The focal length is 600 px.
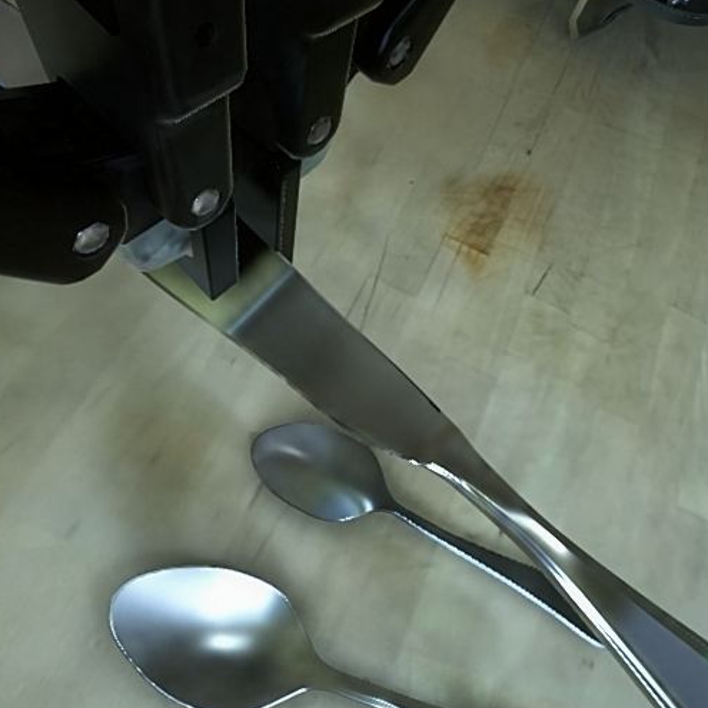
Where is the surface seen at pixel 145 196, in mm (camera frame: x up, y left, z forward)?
(21, 29, 92)

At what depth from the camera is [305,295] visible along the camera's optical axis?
0.416 feet

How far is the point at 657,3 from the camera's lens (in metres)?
0.329

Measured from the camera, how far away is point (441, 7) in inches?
4.07

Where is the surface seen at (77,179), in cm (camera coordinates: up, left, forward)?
(1.9, 3.2, 7.6)

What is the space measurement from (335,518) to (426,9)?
0.157m

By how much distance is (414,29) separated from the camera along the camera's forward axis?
102mm

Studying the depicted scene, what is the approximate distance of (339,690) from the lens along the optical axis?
0.180m

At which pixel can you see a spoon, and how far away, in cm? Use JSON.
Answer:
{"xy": [325, 472], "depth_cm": 21.1}

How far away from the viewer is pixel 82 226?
77 millimetres

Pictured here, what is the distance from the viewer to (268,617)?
0.630 ft

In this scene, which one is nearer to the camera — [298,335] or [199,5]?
[199,5]

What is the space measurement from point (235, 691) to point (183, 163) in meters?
0.163

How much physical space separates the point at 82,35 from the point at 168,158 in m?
0.014

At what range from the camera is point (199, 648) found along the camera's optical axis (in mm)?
180

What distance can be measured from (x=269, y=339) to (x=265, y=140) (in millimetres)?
37

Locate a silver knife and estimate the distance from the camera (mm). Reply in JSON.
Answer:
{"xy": [672, 678], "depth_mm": 114}
